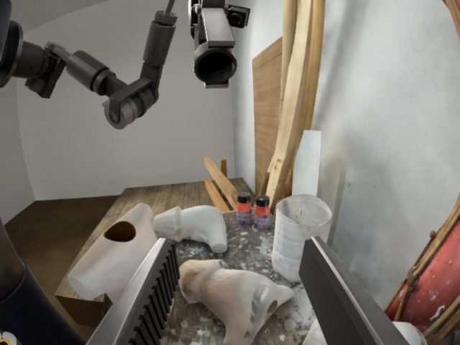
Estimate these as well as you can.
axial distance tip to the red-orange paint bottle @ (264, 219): 38 centimetres
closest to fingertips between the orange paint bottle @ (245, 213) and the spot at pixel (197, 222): The spot at pixel (197, 222)
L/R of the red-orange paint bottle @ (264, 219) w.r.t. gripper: Right
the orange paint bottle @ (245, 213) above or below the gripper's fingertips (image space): Above
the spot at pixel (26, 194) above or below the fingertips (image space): Above
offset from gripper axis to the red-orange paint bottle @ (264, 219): Right 8 centimetres, then down 17 centimetres
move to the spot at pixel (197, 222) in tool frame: Left 8 centimetres, then down 15 centimetres, then forward 32 centimetres
